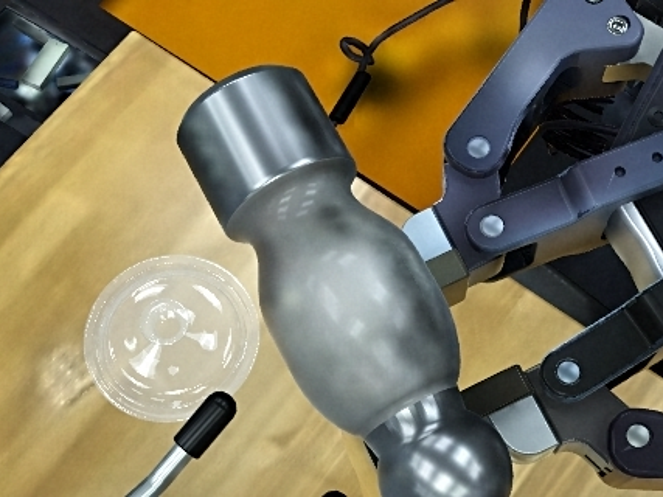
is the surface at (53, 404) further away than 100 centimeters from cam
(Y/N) N
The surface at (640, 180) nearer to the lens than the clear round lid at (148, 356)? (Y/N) Y
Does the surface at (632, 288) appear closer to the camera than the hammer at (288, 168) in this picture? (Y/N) N
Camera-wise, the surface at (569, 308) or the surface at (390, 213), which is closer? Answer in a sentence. Weighing the surface at (569, 308) against the surface at (390, 213) for camera distance, the nearer is the surface at (390, 213).
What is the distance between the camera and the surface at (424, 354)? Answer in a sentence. Seen from the camera, the surface at (424, 354) lies at a depth of 17.9 centimeters.
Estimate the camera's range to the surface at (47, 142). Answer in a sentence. Measured from the camera, the surface at (47, 142) is 66.3 centimeters away.
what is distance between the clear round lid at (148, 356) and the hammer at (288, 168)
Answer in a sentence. The clear round lid at (148, 356) and the hammer at (288, 168) sit about 41.5 centimeters from each other.
